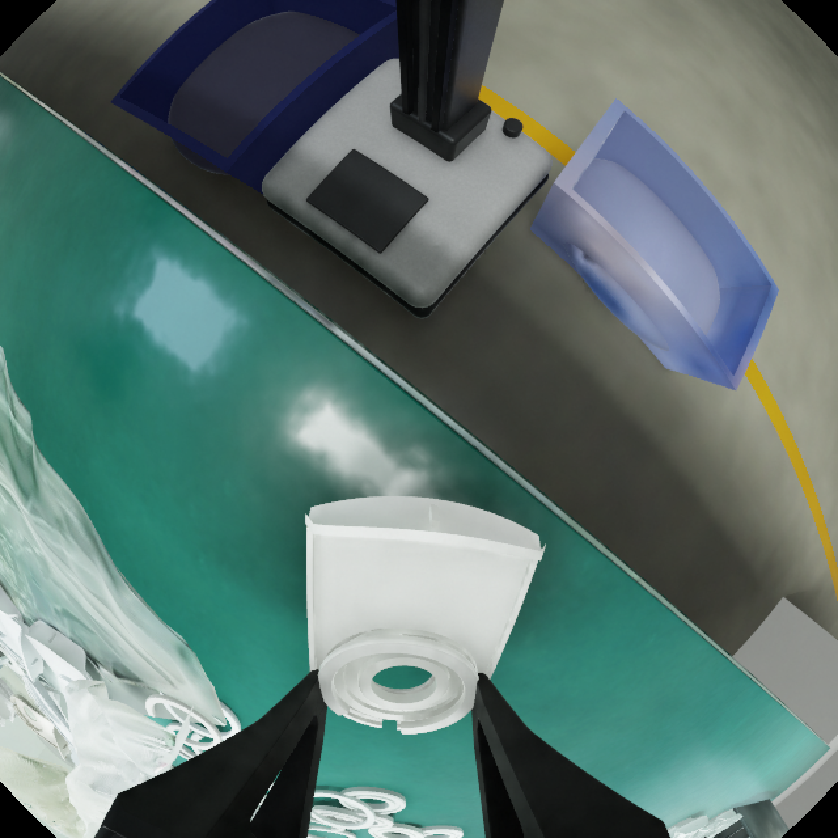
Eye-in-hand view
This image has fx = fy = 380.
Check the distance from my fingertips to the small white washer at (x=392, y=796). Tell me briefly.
Something like 14.8 cm.
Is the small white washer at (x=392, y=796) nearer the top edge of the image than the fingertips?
No.
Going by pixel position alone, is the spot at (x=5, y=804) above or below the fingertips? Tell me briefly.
In the picture, the spot at (x=5, y=804) is below the fingertips.
